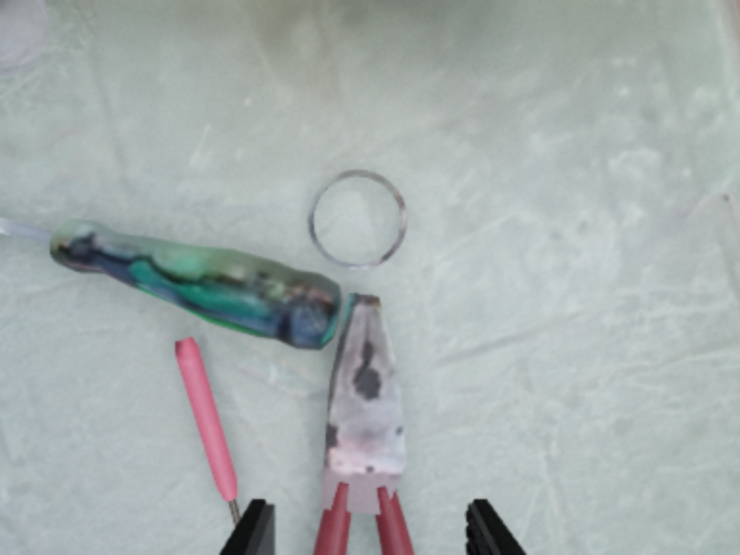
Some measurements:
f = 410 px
fingertips to the thin pink handled screwdriver at 199,376 along approach axis	4 cm
delta to the red handled pliers at 359,411 (gripper frame)	left: 0 cm, up: 2 cm and forward: 4 cm
closest to end effector among point 209,309 and point 303,317	point 303,317
